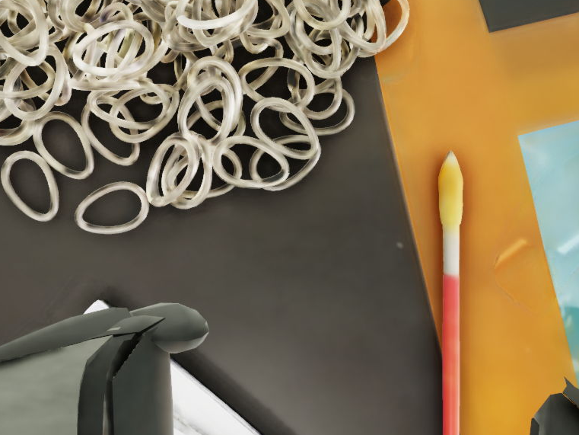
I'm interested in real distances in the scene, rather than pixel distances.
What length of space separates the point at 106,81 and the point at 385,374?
0.157 metres

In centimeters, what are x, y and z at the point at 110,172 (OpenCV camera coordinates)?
(-7.2, -1.8, 21.7)

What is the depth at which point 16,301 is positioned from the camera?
0.725 ft

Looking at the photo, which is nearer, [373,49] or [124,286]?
[373,49]

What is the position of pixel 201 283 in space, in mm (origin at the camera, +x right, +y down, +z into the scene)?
(-35, 26, 216)

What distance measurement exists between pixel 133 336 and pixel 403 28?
17.3 cm

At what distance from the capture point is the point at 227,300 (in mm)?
215

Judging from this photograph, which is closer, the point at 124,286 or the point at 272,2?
the point at 272,2

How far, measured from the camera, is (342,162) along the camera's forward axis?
0.690 feet

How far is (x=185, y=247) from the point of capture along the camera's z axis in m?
0.216

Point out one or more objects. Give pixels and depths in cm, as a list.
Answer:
- red glue brush (453, 212): 19.9 cm
- cream-white ring (93, 70): 19.6 cm

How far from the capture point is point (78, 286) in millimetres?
219

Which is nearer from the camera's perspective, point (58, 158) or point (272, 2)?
point (272, 2)

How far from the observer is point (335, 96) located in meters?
0.202

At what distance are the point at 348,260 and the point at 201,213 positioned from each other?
63mm

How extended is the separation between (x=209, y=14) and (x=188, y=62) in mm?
21

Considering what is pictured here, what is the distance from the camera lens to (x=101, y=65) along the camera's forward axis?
0.216 m

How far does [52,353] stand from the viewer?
0.064 meters
